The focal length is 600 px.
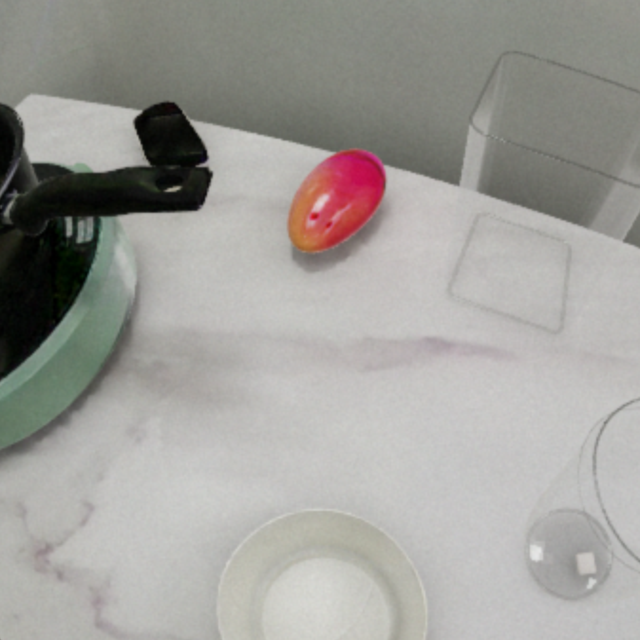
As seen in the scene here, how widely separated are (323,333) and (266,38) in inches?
45.16

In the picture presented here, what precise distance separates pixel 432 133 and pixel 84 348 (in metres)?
1.157

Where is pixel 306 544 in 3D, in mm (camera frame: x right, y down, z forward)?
(-10, 138, 351)

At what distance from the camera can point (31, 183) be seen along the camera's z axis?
40.0 cm

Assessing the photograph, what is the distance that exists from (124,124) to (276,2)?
0.820 m

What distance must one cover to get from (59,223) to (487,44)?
39.30 inches

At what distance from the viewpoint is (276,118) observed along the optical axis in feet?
5.098

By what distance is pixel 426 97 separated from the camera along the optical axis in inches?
51.19

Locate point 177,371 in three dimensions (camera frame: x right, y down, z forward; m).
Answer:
(-0.108, 0.037, 0.441)

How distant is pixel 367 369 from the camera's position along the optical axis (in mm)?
434

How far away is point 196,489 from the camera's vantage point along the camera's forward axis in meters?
0.388

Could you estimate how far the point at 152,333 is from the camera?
0.463 m

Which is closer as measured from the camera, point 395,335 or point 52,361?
point 52,361

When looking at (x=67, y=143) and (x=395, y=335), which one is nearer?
(x=395, y=335)

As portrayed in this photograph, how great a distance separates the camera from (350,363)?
43.8 cm

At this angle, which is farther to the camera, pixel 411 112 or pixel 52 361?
pixel 411 112

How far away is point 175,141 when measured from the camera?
1.866ft
